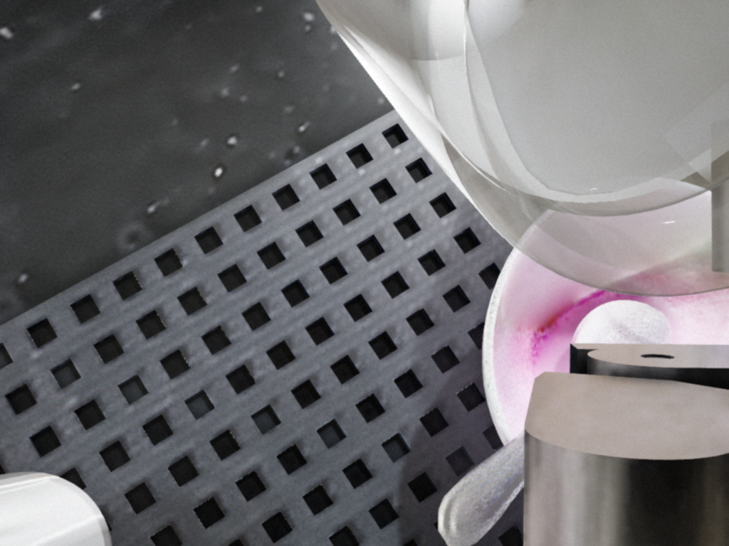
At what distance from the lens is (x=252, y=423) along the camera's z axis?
300mm

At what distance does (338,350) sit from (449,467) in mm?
63

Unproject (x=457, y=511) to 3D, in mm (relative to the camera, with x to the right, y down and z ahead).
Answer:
(26, 67, 219)

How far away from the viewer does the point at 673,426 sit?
0.05m

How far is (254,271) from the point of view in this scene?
31.2 centimetres

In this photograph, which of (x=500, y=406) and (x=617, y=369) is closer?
(x=617, y=369)

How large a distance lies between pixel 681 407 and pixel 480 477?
0.19 m

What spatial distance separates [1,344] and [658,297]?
0.26 meters

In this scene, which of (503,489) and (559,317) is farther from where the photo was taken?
(559,317)

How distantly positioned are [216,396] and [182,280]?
47mm

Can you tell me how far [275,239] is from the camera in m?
0.32

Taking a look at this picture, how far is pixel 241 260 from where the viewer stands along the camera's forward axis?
313 mm

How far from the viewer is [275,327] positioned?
0.31 meters

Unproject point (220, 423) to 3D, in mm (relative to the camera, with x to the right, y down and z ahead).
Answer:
(-55, 57, 298)

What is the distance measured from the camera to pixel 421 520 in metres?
0.30

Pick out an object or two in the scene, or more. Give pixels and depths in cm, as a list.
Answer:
- black plastic drying mat [210,482]: 29.3 cm

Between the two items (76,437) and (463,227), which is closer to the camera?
(76,437)

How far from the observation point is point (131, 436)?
0.29m
